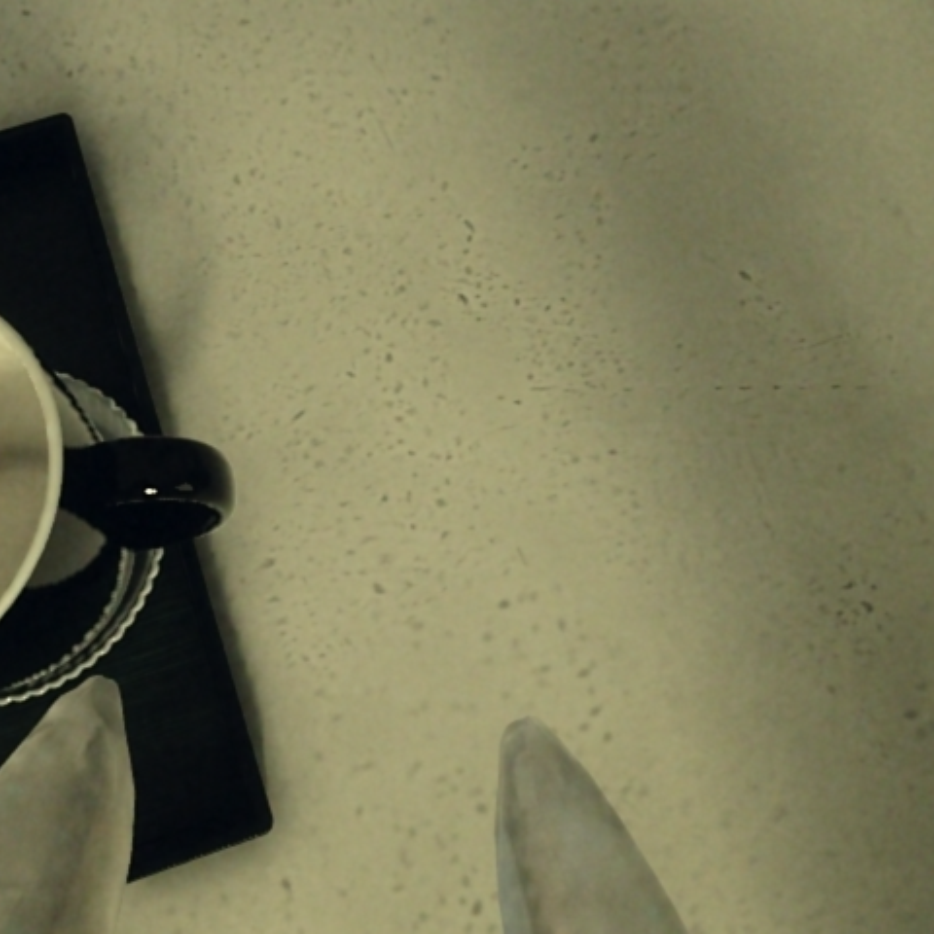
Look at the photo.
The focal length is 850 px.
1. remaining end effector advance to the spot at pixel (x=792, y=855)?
3.7 in.
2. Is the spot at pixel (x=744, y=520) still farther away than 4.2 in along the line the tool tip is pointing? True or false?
True.
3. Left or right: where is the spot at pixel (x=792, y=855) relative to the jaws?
Right.
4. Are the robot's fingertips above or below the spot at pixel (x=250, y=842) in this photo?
Above.
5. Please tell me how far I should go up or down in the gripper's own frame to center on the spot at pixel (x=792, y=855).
5.5 in down.
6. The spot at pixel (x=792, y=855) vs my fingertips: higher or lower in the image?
Lower.
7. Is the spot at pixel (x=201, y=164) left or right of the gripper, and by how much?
2.0 in left.
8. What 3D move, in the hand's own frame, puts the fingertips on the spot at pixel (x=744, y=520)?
5.0 in right, then 2.6 in down, then 6.3 in forward.
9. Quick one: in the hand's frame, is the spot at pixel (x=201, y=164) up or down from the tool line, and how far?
1.1 in up.
